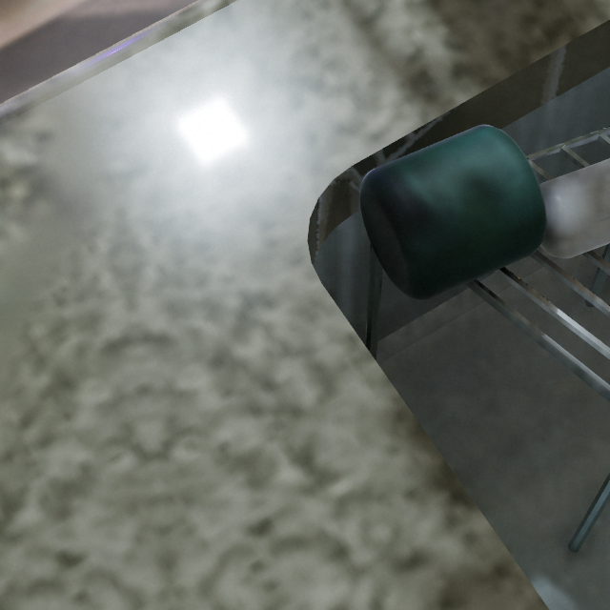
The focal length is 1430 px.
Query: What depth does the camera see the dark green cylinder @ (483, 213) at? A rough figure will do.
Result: Depth: 50 cm.
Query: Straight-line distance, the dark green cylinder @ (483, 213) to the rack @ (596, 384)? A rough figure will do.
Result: Around 8 cm.
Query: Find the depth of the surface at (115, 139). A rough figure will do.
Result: The surface at (115, 139) sits about 54 cm away.
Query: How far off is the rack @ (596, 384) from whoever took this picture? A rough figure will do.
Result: Close to 52 cm.
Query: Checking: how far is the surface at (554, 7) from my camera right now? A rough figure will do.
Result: Close to 55 cm.
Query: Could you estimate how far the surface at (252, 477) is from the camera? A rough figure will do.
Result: About 48 cm.
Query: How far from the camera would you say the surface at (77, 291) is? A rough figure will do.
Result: It's 51 cm away.
